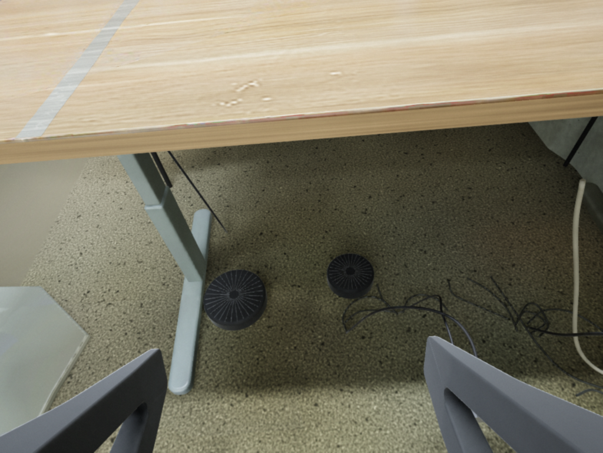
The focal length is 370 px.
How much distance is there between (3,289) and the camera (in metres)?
1.262

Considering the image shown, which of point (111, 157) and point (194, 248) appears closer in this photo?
point (194, 248)

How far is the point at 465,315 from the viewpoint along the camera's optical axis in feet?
3.586

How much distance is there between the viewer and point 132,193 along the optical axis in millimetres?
1552

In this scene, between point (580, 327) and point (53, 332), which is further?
point (53, 332)

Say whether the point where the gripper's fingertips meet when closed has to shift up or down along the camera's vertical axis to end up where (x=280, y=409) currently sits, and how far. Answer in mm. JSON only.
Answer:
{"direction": "down", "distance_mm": 441}

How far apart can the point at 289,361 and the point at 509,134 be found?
4.390 ft

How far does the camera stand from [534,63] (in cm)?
32.1

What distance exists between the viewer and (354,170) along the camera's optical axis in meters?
1.530

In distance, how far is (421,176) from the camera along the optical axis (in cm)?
147.5

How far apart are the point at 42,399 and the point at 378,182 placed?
1300 millimetres

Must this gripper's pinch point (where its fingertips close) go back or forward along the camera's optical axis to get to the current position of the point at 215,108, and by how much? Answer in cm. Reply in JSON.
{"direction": "forward", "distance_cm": 20.6}

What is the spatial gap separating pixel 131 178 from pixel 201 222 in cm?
51.8

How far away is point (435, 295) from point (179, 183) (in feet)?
3.894

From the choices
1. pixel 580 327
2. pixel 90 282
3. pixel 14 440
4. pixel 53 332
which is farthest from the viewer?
pixel 90 282

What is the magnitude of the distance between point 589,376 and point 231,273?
40.75 inches

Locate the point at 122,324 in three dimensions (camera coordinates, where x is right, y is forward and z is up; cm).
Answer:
(-56.9, 116.7, -31.1)

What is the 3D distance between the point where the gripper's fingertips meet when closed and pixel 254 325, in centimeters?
105.9

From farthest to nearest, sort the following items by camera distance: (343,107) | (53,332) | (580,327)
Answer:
(53,332) → (580,327) → (343,107)

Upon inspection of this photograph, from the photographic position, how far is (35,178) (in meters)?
1.672

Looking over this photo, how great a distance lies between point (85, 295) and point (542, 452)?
1432mm

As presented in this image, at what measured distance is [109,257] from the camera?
1344 millimetres

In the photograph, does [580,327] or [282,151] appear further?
[282,151]

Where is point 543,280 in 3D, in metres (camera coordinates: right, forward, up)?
(0.754, 1.143, -0.168)

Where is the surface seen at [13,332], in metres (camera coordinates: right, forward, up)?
(-0.902, 1.153, -0.332)

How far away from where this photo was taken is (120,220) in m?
1.458

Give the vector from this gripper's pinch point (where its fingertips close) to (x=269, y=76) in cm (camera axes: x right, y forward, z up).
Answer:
(-2.8, 23.4, 18.1)
